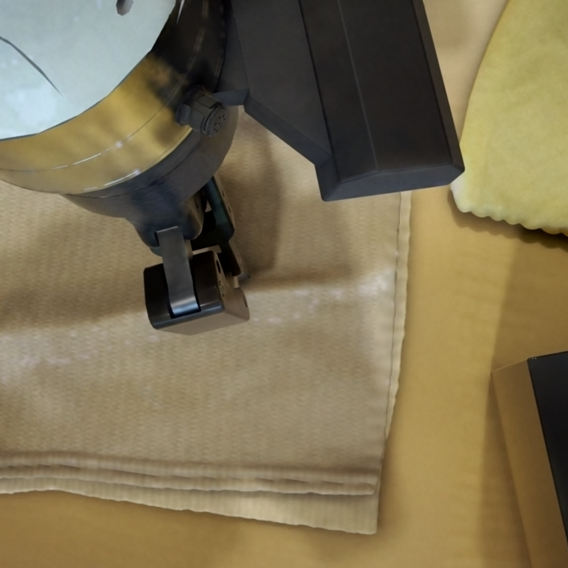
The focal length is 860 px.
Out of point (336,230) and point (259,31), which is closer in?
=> point (259,31)
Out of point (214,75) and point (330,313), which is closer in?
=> point (214,75)
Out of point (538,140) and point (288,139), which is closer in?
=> point (288,139)
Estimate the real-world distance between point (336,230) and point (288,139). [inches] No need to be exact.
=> 7
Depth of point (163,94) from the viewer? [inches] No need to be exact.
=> 8
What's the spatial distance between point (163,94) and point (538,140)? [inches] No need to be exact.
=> 9
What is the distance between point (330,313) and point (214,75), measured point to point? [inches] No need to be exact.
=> 7
